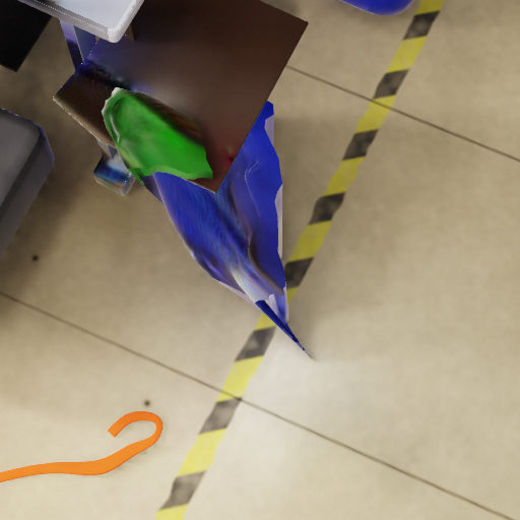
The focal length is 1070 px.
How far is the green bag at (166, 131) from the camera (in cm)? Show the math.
Real span ≈ 14.3 cm
Endpoints: (115, 146), (195, 123)
Apparent span = sqrt((195 - 115)^2 + (146 - 123)^2) = 83 px
Distance from the camera = focal length * real span / apparent span = 1070 * 14.3 / 83 = 184.3 cm
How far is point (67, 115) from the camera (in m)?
2.56
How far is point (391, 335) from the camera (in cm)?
241.3
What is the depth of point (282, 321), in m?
2.30
